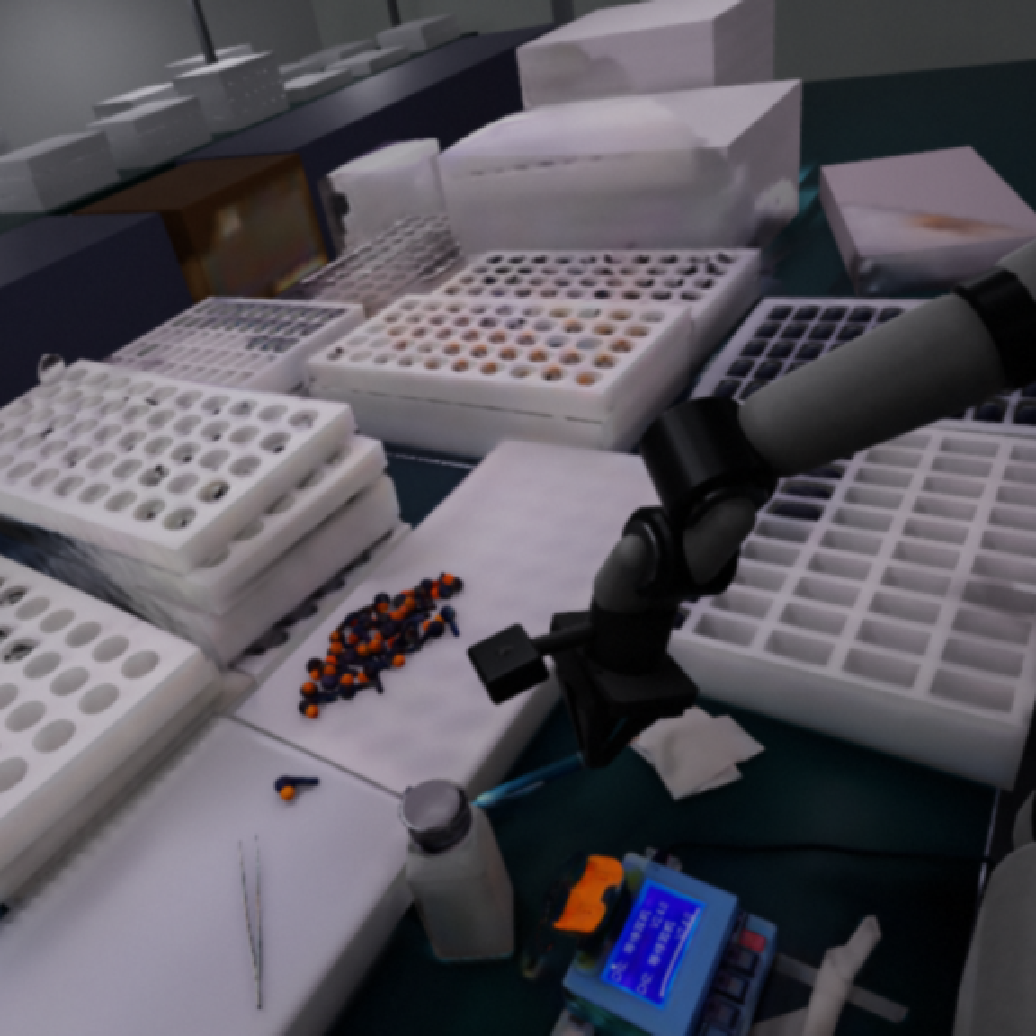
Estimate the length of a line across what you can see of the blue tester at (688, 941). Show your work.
True span ≈ 12.6 cm
Edge pixels: (577, 941), (776, 941)
Span in pixels = 776 − 577 = 199 px
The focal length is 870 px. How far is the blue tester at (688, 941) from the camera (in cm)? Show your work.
Distance = focal length × true span ÷ span in pixels = 870 × 12.6 ÷ 199 = 55.1 cm
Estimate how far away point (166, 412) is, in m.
1.014
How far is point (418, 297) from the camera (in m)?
1.382
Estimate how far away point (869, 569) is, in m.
0.760
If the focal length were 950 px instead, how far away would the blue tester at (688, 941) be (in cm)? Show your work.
Distance = focal length × true span ÷ span in pixels = 950 × 12.6 ÷ 199 = 60.2 cm
